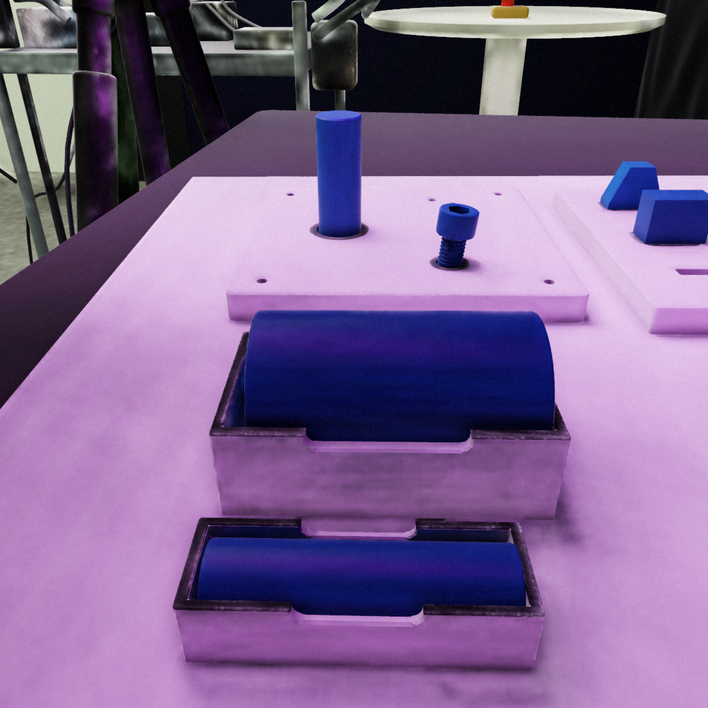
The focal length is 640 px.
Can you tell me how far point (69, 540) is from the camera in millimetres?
123

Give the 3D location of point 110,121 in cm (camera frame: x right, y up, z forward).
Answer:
(-17.0, 16.2, 44.5)

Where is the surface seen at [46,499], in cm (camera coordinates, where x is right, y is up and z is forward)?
(-6.3, -3.0, 13.2)

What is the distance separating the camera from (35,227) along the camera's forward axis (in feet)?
4.072

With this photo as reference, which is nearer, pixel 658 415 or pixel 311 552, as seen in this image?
pixel 311 552

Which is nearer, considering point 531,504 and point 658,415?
point 531,504

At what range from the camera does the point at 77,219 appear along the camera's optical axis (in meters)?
0.462

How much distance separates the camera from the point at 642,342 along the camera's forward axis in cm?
18.7

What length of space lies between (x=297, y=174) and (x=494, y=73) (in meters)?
1.264

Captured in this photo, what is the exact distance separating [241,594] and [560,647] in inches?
2.03

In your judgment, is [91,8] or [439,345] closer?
[439,345]

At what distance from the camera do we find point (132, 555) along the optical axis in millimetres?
120

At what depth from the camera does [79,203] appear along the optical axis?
1.497 ft

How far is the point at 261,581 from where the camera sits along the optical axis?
9.9 centimetres

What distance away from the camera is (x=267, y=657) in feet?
0.329

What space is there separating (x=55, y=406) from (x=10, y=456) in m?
0.019

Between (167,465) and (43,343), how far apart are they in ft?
0.280
